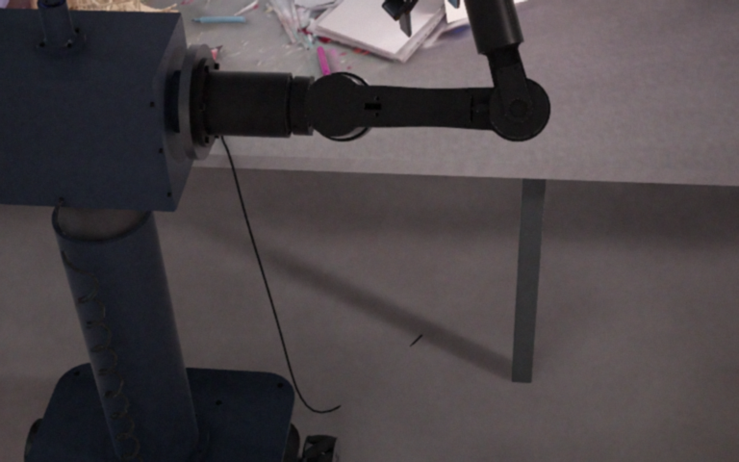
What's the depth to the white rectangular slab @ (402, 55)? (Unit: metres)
2.40 metres
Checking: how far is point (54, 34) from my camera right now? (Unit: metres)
1.69 metres
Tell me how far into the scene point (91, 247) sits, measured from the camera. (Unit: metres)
1.88 metres
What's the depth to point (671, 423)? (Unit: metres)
2.65 metres
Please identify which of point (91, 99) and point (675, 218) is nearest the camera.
Point (91, 99)
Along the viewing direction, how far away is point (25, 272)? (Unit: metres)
3.09 metres
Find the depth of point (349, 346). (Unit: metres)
2.86 metres
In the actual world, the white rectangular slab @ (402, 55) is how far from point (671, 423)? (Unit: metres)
0.99 metres
